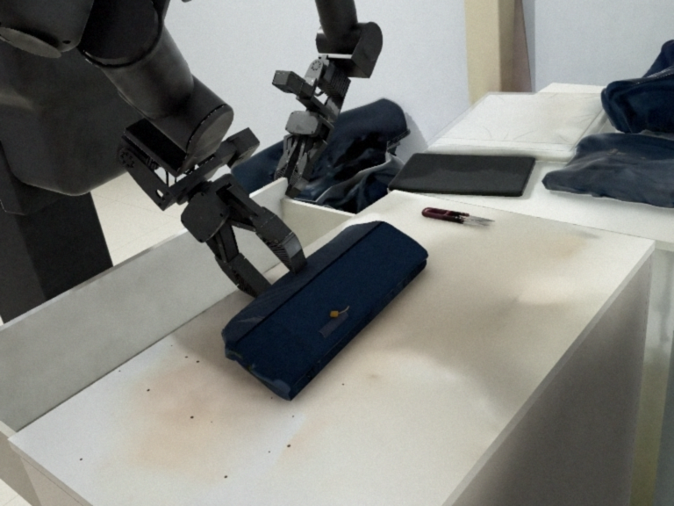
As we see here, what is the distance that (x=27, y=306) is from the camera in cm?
121.6

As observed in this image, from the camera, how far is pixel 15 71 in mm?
860

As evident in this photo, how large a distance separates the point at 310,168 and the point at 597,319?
2.347 ft

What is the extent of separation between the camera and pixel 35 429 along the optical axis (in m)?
0.761

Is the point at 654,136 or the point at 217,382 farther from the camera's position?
the point at 654,136

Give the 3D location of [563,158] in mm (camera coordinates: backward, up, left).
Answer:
(-1345, 181, -436)

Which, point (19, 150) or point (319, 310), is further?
point (19, 150)

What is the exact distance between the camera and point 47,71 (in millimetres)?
871

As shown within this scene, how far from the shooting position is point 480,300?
0.875 meters

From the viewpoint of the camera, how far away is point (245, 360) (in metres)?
0.745

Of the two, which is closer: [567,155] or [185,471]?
[185,471]

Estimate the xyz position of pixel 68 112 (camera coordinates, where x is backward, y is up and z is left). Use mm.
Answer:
(-936, 188, 358)

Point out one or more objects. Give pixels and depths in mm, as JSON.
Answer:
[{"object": "plastic bag", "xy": [533, 112], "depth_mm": 1578}, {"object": "black rectangular slab", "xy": [463, 168], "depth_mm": 1367}, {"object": "dark red thread snips", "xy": [433, 214], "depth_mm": 1091}, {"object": "dark denim jeans", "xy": [268, 327], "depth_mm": 771}, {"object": "blue-grey jeans", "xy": [615, 167], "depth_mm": 1196}]

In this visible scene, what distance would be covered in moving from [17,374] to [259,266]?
49.4cm

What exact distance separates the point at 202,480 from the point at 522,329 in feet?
1.292

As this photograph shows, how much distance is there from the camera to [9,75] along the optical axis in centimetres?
86.4

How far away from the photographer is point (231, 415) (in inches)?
29.19

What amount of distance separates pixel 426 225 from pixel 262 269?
0.424 m
